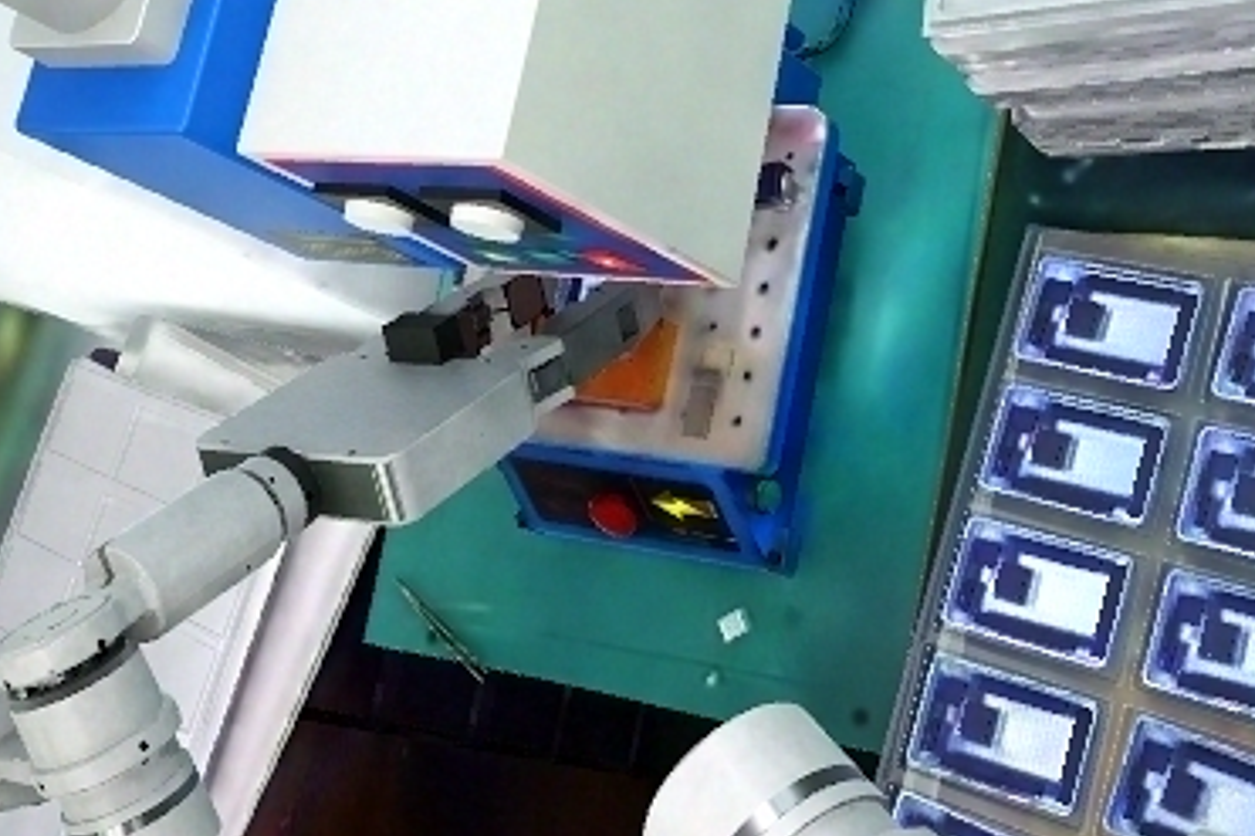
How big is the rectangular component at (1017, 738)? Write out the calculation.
True span: about 10.3 cm
Endpoints: (920, 709), (1088, 760)
Span in the image = sqrt((1088 - 920)^2 + (760 - 709)^2) = 176 px
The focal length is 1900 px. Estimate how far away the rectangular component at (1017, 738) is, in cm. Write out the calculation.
Distance = focal length * true span / span in the image = 1900 * 10.3 / 176 = 111.2 cm
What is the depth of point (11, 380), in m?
2.950
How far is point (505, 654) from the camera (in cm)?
135.0
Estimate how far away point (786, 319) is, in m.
1.182
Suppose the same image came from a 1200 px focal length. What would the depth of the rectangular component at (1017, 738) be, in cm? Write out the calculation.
Distance = focal length * true span / span in the image = 1200 * 10.3 / 176 = 70.2 cm
